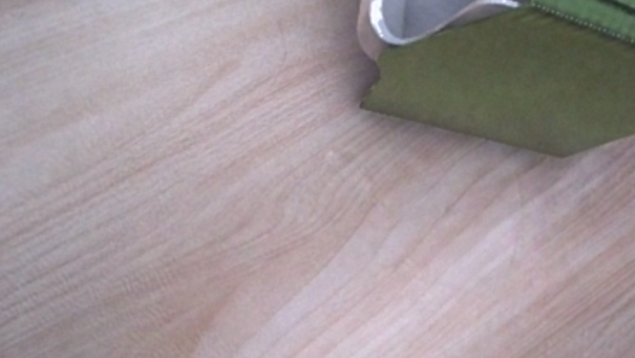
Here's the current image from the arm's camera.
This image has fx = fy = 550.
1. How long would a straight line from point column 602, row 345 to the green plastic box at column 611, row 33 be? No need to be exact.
About 21 centimetres.
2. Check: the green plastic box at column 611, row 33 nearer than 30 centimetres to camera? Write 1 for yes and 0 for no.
1
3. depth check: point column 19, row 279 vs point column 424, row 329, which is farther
Point column 424, row 329.
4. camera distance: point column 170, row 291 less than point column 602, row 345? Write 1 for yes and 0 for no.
1
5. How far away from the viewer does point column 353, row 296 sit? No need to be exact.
About 28 centimetres.
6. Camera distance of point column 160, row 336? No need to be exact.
About 25 centimetres.
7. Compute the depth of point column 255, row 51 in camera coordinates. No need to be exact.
About 29 centimetres.
